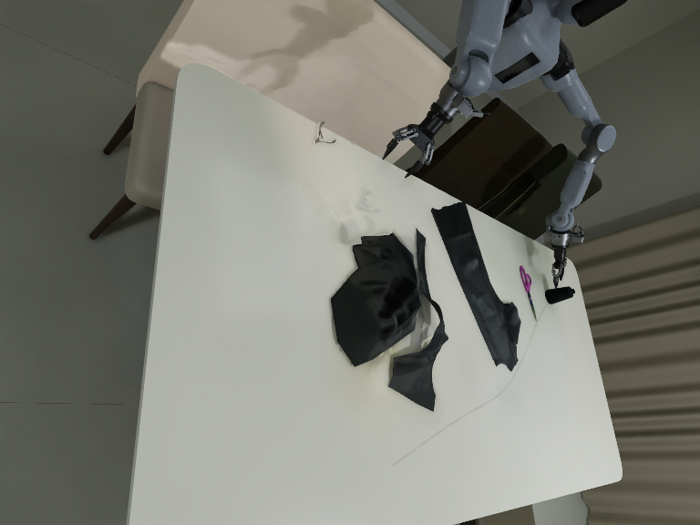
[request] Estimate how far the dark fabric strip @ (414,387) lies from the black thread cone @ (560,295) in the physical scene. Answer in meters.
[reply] Approximately 1.10 m
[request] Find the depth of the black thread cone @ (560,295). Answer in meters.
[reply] Approximately 2.06 m
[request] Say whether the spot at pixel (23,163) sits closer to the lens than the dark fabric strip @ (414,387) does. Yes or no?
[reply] No
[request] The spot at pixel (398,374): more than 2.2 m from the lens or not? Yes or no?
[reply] No
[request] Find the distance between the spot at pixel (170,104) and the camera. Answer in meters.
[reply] Approximately 1.36 m
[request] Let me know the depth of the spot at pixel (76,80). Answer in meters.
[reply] Approximately 1.68 m
